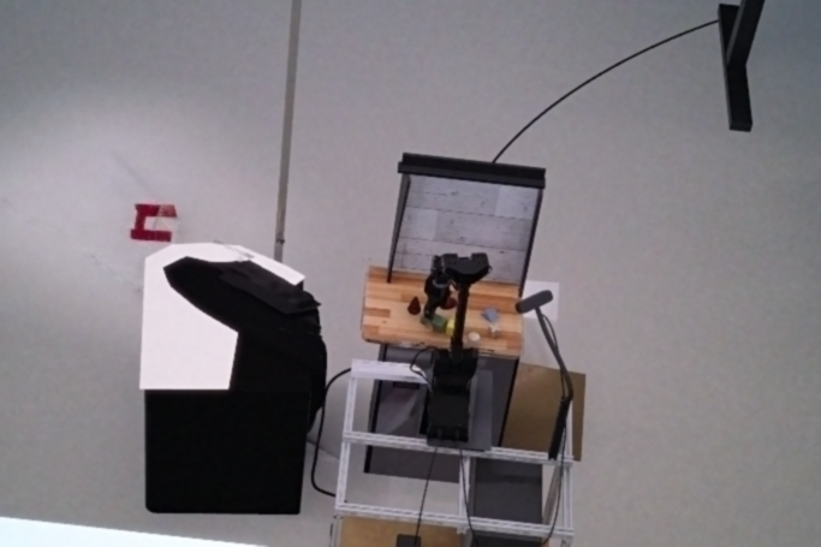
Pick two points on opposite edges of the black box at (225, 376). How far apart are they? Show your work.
Real span ~ 41.0 cm
Edge pixels: (140, 376), (310, 376)
Span in pixels = 310 - 140 = 170 px
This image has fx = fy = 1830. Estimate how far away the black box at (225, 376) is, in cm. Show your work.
Depth = focal length * real span / span in pixels = 1830 * 41.0 / 170 = 441.4 cm
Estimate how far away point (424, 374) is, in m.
4.392
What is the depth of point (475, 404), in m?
4.334
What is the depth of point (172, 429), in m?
4.497
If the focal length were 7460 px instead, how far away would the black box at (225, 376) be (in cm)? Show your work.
Depth = focal length * real span / span in pixels = 7460 * 41.0 / 170 = 1799.2 cm
